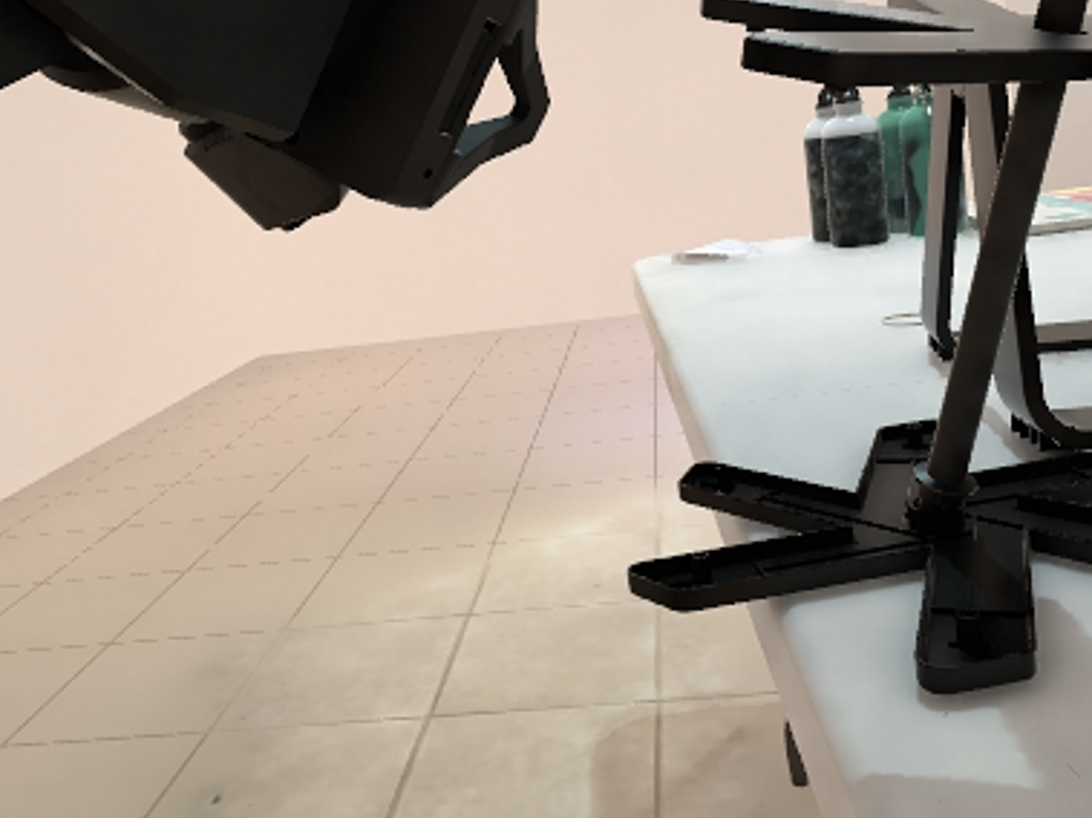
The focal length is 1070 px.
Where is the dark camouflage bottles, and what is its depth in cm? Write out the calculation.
Pixel: (845, 188)
Endpoints: (848, 104), (861, 247)
Size in the image = sqrt((861 - 848)^2 + (247 - 104)^2) = 144 px
Actual size ≈ 18.1 cm
Distance = focal length * actual size / size in the image = 1070 * 18.1 / 144 = 134.5 cm
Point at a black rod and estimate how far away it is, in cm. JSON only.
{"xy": [937, 496], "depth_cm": 43.5}
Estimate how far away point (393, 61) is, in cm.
23.0
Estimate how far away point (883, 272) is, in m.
1.141
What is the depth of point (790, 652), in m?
0.378
